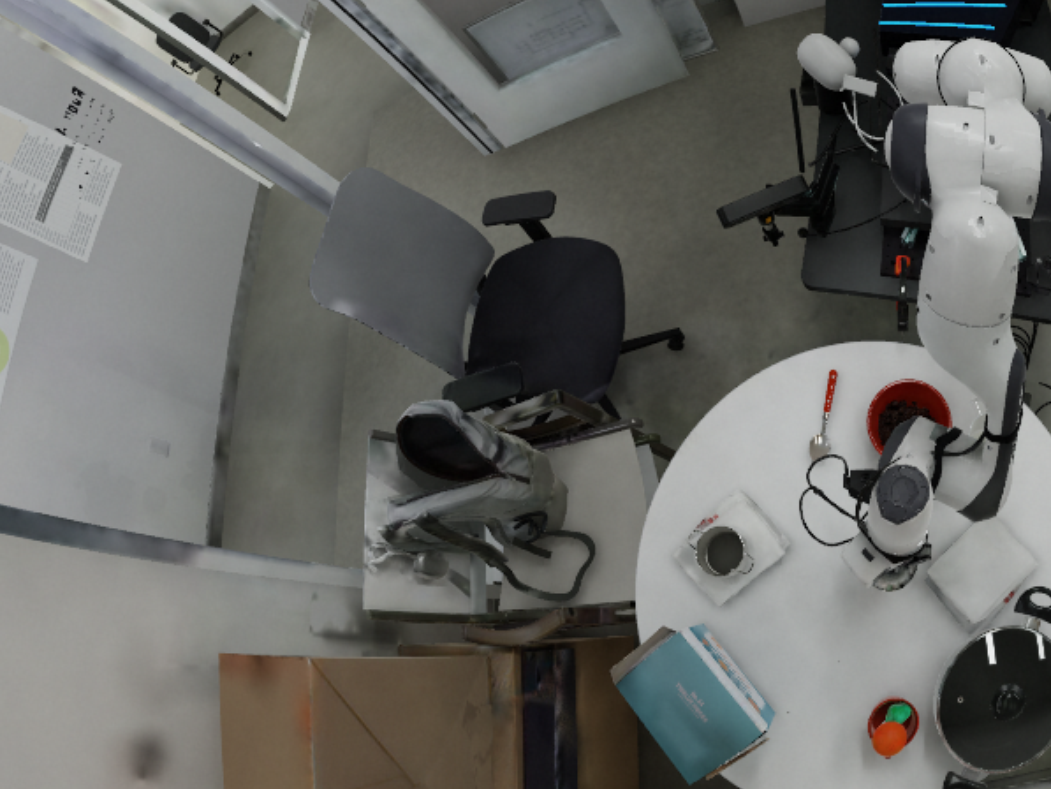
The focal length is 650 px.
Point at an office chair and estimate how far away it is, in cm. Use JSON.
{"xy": [416, 268], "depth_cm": 173.7}
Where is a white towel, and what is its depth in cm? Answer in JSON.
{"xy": [995, 560], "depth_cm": 87.5}
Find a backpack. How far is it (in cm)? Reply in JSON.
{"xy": [455, 462], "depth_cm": 137.2}
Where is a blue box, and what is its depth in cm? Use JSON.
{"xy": [689, 668], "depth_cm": 98.7}
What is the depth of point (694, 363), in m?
2.09
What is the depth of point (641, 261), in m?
2.30
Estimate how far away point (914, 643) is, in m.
0.94
